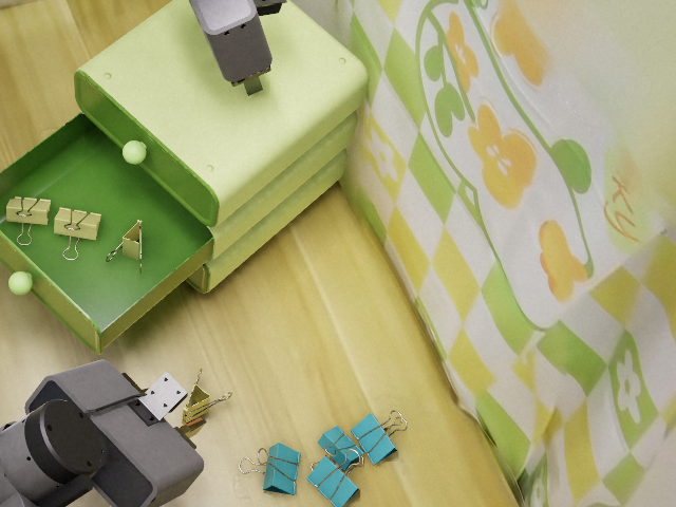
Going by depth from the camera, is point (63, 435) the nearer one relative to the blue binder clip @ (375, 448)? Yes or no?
Yes
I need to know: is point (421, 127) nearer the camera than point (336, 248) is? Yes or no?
Yes
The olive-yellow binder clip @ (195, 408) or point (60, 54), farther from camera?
Point (60, 54)
